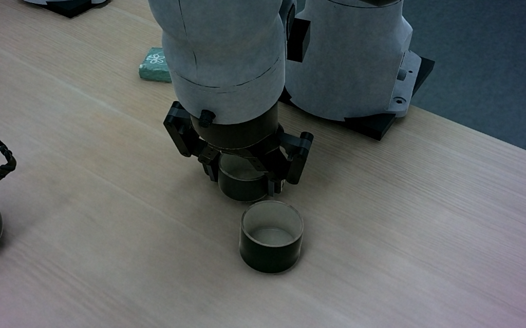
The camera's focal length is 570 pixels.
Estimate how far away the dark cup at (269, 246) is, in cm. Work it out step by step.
Physical size ~ 6.8 cm
Edges: (266, 273), (275, 200)
Size in the image = sqrt((275 - 266)**2 + (273 - 200)**2) = 74 px
Distance = focal length * physical size / size in the image = 570 * 6.8 / 74 = 52.4 cm
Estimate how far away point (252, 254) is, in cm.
50.0
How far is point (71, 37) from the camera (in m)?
0.809
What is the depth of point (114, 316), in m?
0.469
